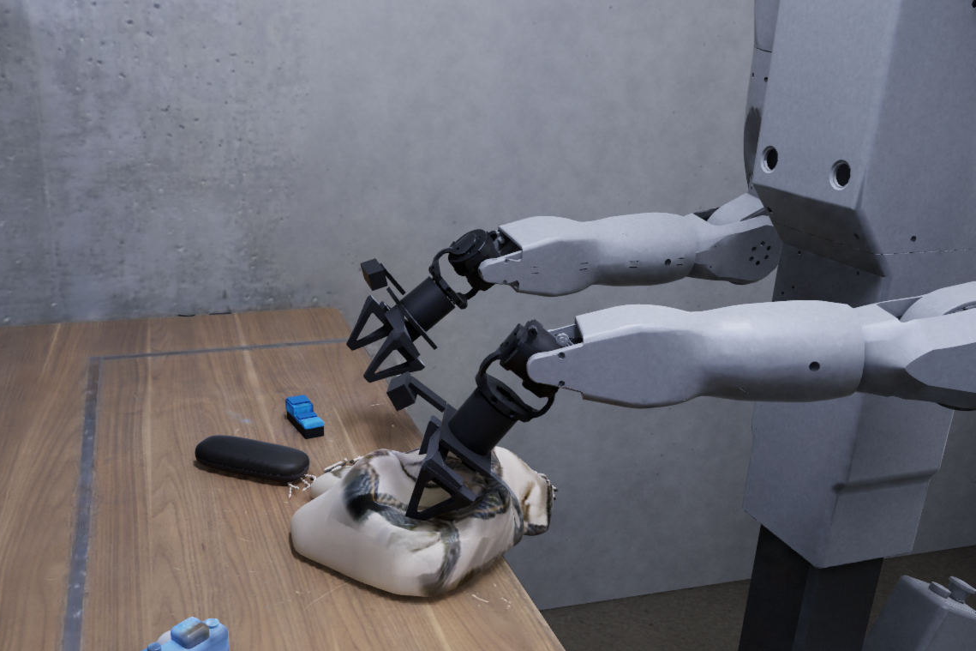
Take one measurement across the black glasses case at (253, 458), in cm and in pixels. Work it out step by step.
Actual span ≈ 15.9 cm
Edge pixels: (196, 447), (308, 469)
Span in pixels = sqrt((308 - 196)^2 + (469 - 447)^2) = 114 px
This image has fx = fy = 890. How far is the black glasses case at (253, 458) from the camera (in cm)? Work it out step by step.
Distance = focal length * actual span / span in pixels = 890 * 15.9 / 114 = 124.1 cm
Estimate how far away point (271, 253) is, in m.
1.859
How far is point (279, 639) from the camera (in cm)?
88.6
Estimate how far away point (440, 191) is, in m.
1.911
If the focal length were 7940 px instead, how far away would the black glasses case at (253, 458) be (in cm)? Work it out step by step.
Distance = focal length * actual span / span in pixels = 7940 * 15.9 / 114 = 1107.4 cm
